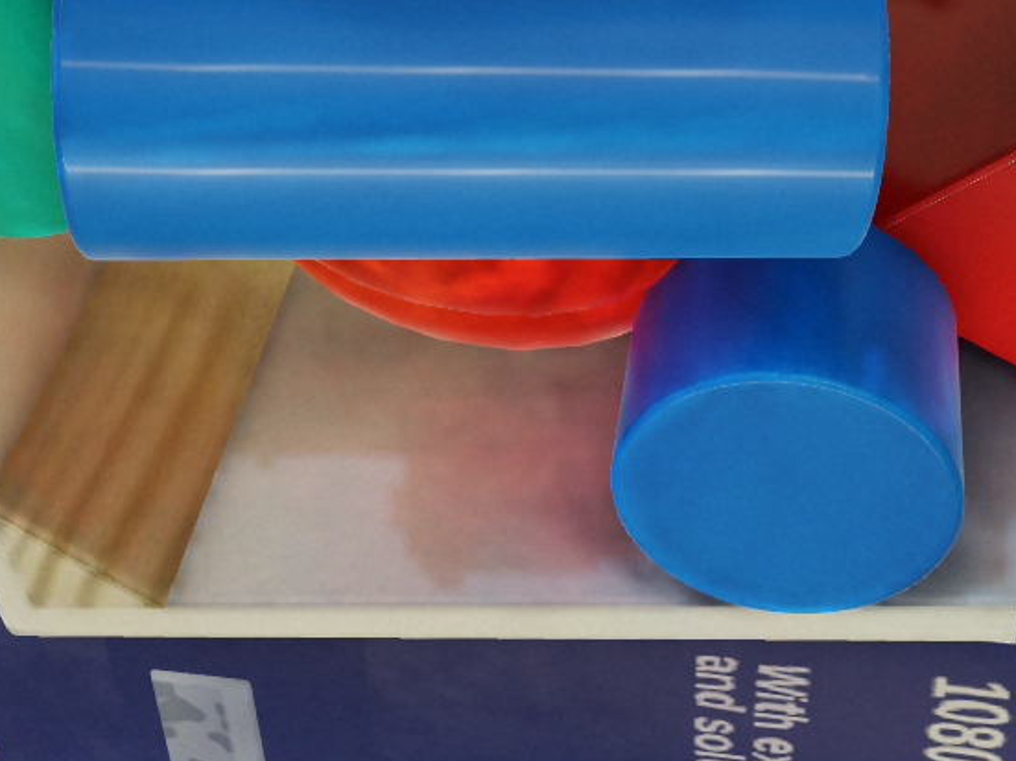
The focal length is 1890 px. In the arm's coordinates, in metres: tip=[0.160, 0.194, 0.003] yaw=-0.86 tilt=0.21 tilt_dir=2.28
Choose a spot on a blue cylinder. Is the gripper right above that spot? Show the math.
Blue cylinder: pixel (744, 433)
Where the gripper would land: (448, 195)
Offset right in the picture ≈ 0.024 m
Offset up in the picture ≈ -0.029 m
Picture right, in the arm's axes = (cos(yaw), sin(yaw)) = (cos(-0.86), sin(-0.86)) = (0.652, -0.758)
Picture up, in the arm's axes = (-sin(yaw), cos(yaw)) = (0.758, 0.652)
Move = offset right × picture right + offset up × picture up = 0.024 × (0.652, -0.758) + (-0.029) × (0.758, 0.652) = (-0.006, -0.037) m
New position = tip + move = (0.160, 0.194) + (-0.006, -0.037) = (0.154, 0.157) m
Distance to move = √((-0.006)² + (-0.037)²) = 0.037 m
Lined up (within 0.02 m)? 0.037 ≥ 0.02, so no
